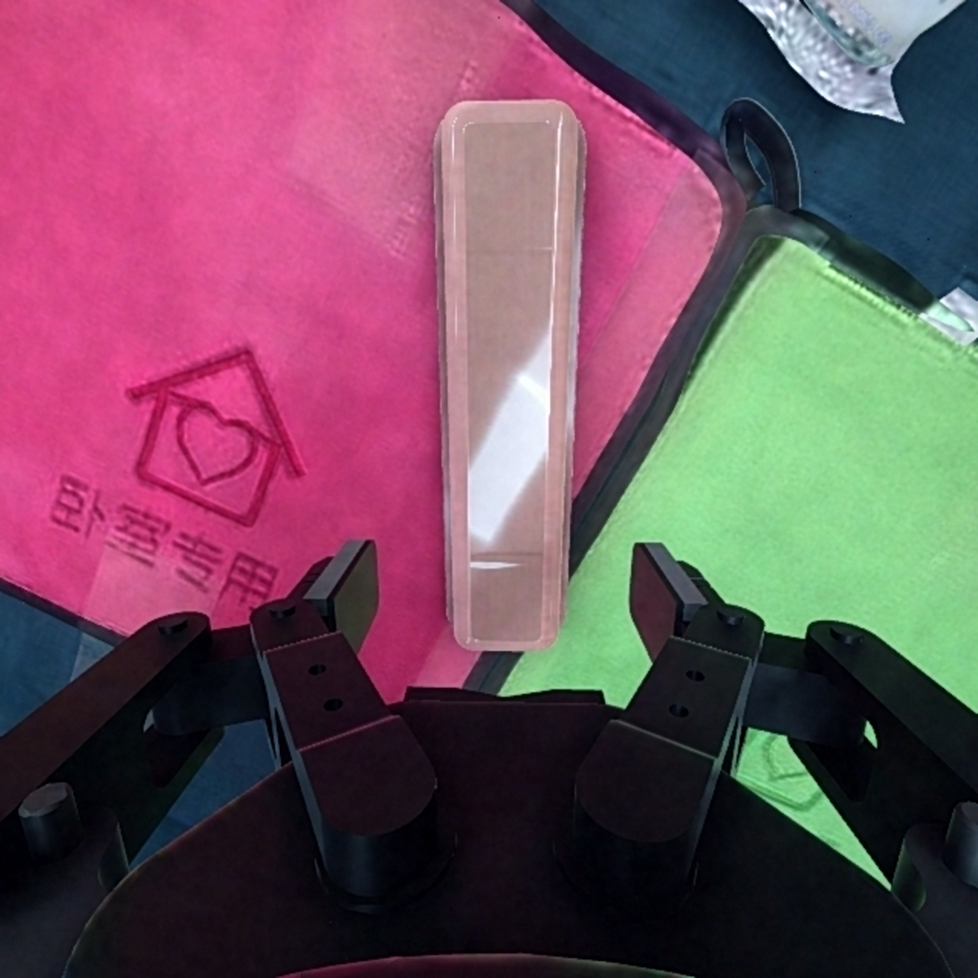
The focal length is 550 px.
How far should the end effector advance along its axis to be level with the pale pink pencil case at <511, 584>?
The pale pink pencil case: 5.2 cm.
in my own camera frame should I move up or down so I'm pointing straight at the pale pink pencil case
In the picture, down.
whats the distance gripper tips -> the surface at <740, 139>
16.8 cm from the fingertips.
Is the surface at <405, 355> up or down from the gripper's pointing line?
Move up.
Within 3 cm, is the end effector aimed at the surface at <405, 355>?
No
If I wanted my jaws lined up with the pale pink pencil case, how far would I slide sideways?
Something like 0.3 cm right.
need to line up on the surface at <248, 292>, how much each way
Correction is 9.8 cm left and 7.8 cm up.
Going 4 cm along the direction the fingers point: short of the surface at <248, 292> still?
Yes
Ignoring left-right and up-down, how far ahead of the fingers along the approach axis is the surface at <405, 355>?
It's 7.9 cm.
